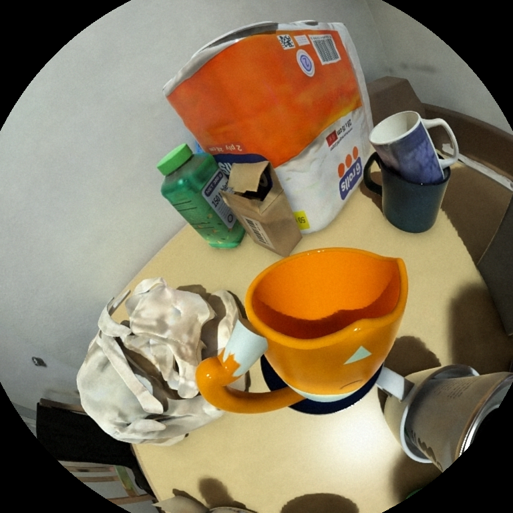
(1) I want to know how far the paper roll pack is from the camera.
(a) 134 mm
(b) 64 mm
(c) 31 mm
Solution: a
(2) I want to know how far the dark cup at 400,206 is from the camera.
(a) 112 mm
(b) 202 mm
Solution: b
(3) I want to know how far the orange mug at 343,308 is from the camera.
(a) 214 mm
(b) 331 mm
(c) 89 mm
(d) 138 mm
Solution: d
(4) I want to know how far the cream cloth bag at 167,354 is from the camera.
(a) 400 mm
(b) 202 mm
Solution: b
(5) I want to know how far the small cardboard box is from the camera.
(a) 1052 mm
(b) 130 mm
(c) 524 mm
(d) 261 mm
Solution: d
